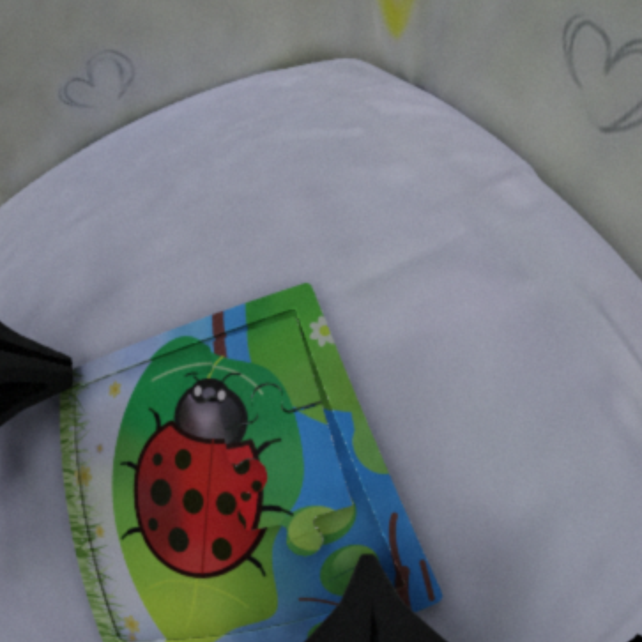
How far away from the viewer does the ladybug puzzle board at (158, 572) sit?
approximately 10.4 centimeters
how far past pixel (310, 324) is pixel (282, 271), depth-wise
approximately 2.3 centimeters
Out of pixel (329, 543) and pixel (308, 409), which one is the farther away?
pixel (308, 409)
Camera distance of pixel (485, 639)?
approximately 8.0 centimeters
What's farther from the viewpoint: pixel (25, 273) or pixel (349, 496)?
pixel (25, 273)
